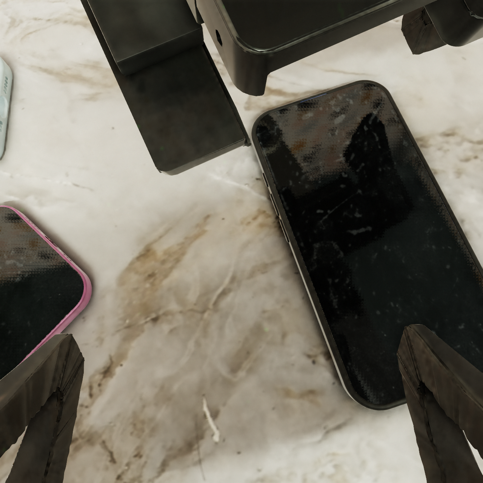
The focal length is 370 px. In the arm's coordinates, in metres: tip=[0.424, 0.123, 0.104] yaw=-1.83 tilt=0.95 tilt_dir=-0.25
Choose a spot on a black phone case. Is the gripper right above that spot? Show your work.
Black phone case: pixel (268, 176)
Going straight down, the gripper lands at: (248, 346)
Offset right in the picture: about 0.012 m
Offset up in the picture: about 0.080 m
Picture right, in the arm's axes = (cos(yaw), sin(yaw)) = (cos(-1.83), sin(-1.83)) = (-0.256, -0.967)
Picture up, in the arm's axes = (-sin(yaw), cos(yaw)) = (0.967, -0.256)
Move = offset right * picture right + offset up * picture up = 0.012 * (-0.256, -0.967) + 0.080 * (0.967, -0.256) = (0.074, -0.032) m
Goal = tip + move = (0.424, 0.123) + (0.074, -0.032) = (0.498, 0.091) m
Length of the move = sqrt(0.074^2 + (-0.032)^2) = 0.081 m
Lined up (within 0.02 m)? 0.081 >= 0.02, so no
